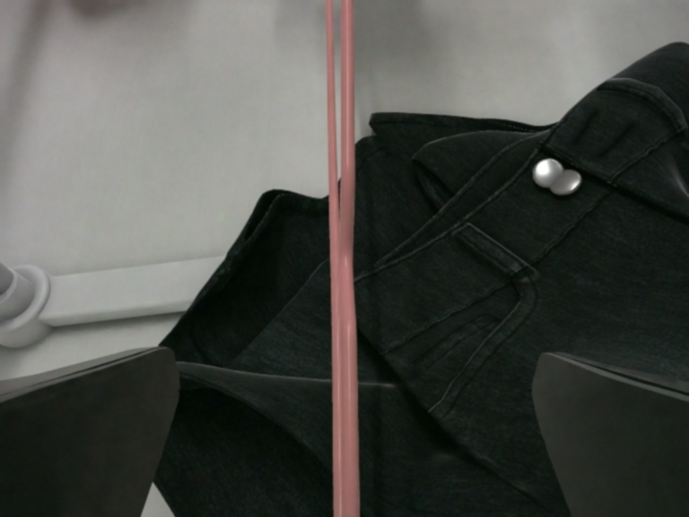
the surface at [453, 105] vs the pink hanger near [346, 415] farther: surface at [453, 105]
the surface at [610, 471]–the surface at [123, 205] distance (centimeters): 40.6
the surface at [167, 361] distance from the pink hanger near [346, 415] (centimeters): 3.9
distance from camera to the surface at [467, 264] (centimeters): 32.4
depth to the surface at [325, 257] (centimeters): 37.1
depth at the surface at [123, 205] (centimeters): 42.9
